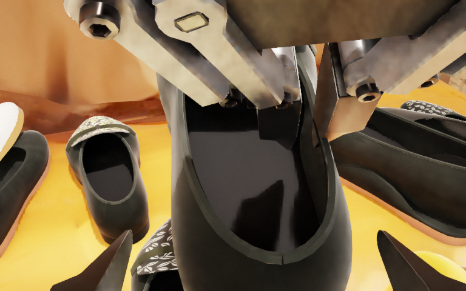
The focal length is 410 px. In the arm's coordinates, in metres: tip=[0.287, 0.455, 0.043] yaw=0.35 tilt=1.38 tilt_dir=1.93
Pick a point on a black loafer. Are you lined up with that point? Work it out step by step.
Black loafer: pixel (110, 183)
Where the gripper would land if lowered straight down: (254, 247)
Gap right in the image ≈ -0.159 m
Gap up in the image ≈ 0.262 m
Image right, in the arm's axes = (cos(yaw), sin(yaw)) = (cos(0.35), sin(0.35)) = (0.939, 0.343)
Image up, in the arm's axes = (-sin(yaw), cos(yaw)) = (-0.343, 0.939)
Move = gap right × image right + gap up × image up = -0.159 × (0.939, 0.343) + 0.262 × (-0.343, 0.939) = (-0.239, 0.191) m
Goal = tip + move = (0.287, 0.455) + (-0.239, 0.191) = (0.048, 0.646) m
Length of the move = √((-0.239)² + 0.191²) = 0.306 m
Lined up (within 0.02 m)? 0.306 ≥ 0.02, so no
